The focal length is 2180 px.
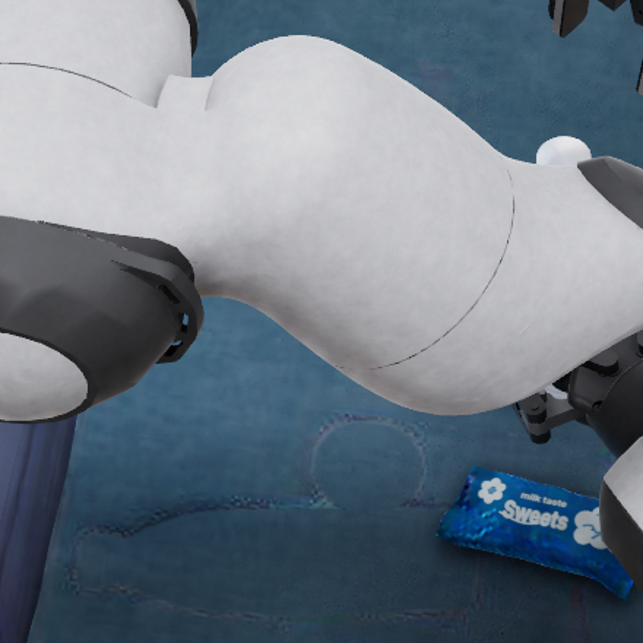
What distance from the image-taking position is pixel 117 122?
810mm

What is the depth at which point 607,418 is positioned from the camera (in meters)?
1.197

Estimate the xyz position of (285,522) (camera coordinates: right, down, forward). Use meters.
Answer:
(-0.022, 0.126, 1.367)

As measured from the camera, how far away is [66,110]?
2.630ft

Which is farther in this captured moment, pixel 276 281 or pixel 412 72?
pixel 412 72

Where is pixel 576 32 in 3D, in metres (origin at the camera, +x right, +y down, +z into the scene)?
(0.183, -0.206, 1.568)

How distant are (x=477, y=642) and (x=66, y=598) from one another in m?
0.253

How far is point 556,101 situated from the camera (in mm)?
1536

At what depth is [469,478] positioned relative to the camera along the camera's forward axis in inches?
54.06

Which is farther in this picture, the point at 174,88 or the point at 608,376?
the point at 608,376

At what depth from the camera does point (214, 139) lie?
81.3cm

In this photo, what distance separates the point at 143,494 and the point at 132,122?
0.594 metres

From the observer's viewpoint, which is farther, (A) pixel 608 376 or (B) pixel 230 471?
(B) pixel 230 471

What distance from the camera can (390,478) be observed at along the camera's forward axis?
1.382 metres

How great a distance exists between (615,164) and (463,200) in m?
0.112

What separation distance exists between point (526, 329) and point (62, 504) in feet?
1.884

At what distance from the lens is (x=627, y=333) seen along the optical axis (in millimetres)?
910

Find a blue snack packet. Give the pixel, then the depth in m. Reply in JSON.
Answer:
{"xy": [516, 509], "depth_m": 1.352}
